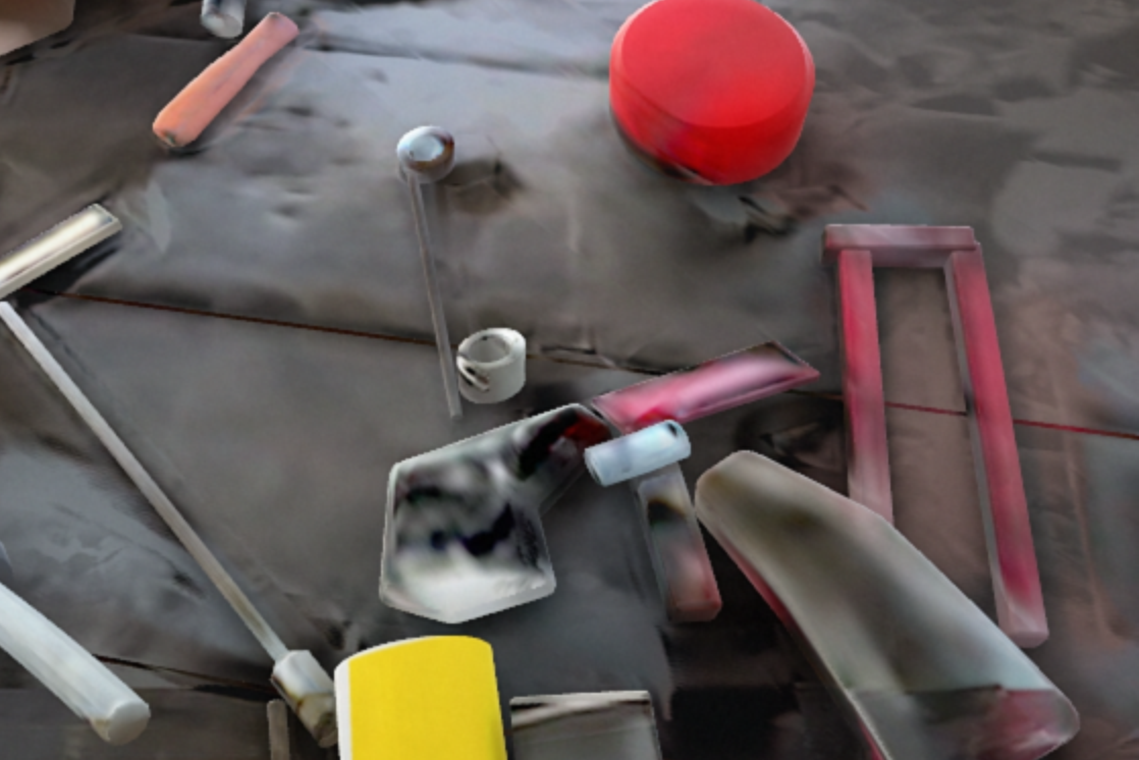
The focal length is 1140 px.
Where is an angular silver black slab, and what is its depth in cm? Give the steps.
Position in the image: (447, 498)
Edges: (470, 438), (525, 602)
Apparent size = sqrt((525 - 470)^2 + (602 - 438)^2) = 173 px
True size: about 6.8 cm
Distance from the camera = focal length * true size / apparent size = 1140 * 6.8 / 173 = 44.8 cm
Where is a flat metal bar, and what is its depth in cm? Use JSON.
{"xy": [58, 239], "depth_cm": 53.4}
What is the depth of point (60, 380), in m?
0.494
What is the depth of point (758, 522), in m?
0.429
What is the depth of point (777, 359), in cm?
47.2
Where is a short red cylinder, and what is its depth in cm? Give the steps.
Position in the image: (683, 84)
Edges: (609, 87), (812, 87)
Apparent size = 812 - 609 = 203 px
True size: about 9.3 cm
Distance from the camera = focal length * true size / apparent size = 1140 * 9.3 / 203 = 52.2 cm
